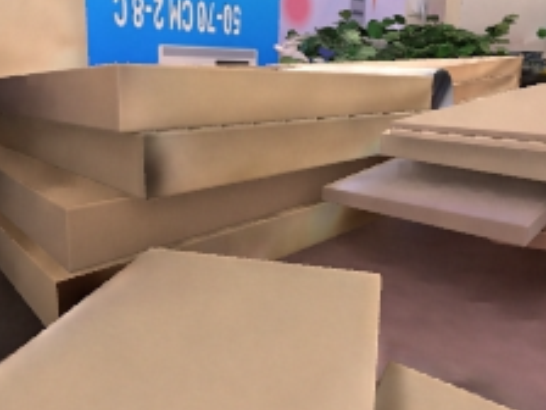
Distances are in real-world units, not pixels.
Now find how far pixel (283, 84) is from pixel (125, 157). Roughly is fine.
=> 8 cm
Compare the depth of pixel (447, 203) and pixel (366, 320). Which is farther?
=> pixel (447, 203)
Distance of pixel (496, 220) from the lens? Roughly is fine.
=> 15 cm
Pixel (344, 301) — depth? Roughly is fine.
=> 12 cm
